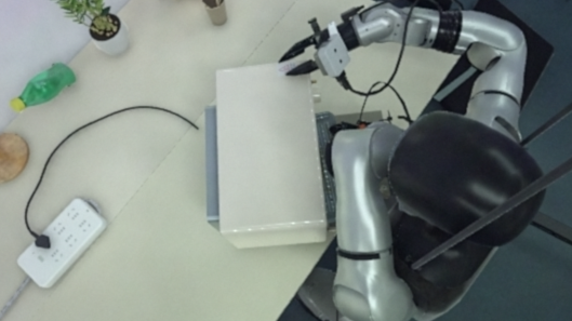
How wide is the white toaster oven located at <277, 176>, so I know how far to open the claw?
198 millimeters
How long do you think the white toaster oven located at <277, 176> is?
324 millimeters
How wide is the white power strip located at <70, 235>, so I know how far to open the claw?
91 millimeters
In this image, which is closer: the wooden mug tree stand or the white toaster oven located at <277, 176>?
the white toaster oven
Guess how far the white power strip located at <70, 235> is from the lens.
919 millimeters
